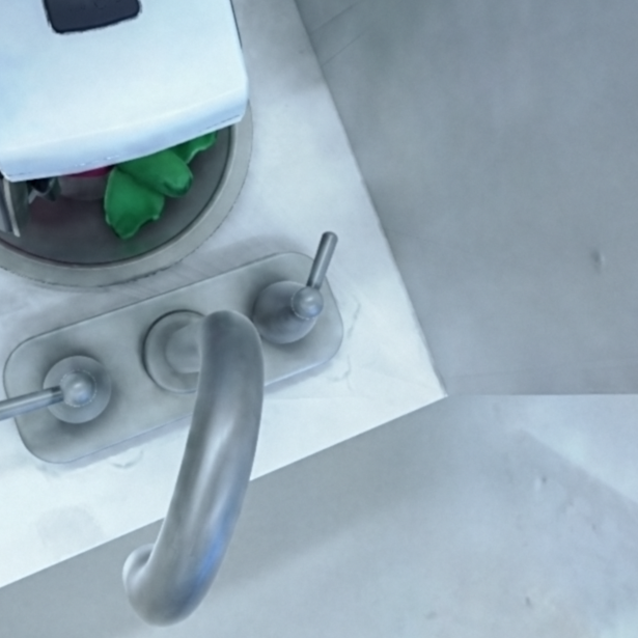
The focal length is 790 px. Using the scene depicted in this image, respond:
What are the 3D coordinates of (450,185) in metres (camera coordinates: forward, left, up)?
(0.338, -0.057, 0.058)

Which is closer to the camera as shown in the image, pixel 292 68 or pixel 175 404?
pixel 175 404

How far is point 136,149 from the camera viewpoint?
18.4 centimetres

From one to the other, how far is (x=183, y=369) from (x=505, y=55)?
0.585ft

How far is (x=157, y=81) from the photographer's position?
0.18 m

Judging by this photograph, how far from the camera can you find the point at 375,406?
0.40 m

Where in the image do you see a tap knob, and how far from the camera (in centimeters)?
[89, 389], 29.9 centimeters

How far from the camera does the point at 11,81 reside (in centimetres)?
16.8

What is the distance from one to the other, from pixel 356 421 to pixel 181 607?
188 mm

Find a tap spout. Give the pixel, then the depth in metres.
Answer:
(231, 381), 0.223 metres

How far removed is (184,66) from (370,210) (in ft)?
0.80

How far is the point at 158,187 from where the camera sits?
0.40 meters

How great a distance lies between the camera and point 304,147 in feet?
1.33

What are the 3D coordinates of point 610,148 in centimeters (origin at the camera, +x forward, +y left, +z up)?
(24.6, -9.0, 5.3)

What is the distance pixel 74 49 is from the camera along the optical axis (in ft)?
0.56

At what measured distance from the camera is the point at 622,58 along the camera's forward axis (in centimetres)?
22.8

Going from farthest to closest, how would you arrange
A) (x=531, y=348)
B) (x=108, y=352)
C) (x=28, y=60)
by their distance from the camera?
(x=108, y=352)
(x=531, y=348)
(x=28, y=60)

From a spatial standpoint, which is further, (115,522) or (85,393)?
(115,522)

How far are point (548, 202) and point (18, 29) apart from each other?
19.0 centimetres
